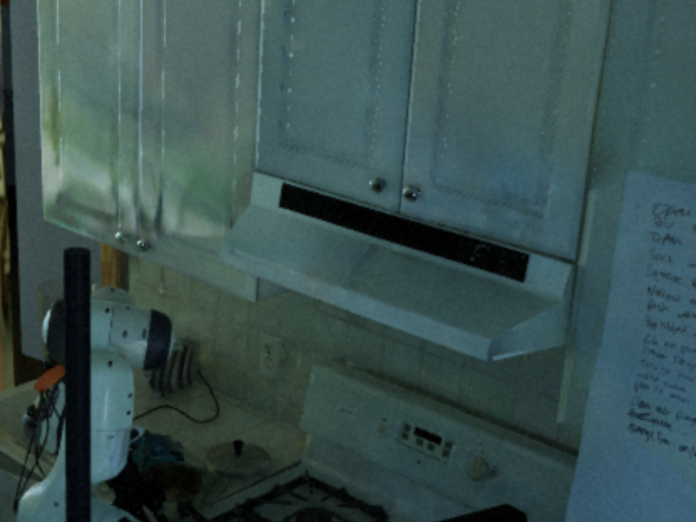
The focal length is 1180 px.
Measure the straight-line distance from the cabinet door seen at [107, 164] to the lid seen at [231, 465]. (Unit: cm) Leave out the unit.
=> 77
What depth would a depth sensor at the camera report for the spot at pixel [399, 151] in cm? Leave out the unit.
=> 221
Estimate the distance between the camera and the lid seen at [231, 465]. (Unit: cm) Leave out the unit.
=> 276
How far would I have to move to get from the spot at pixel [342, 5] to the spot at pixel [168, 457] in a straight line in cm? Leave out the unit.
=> 119
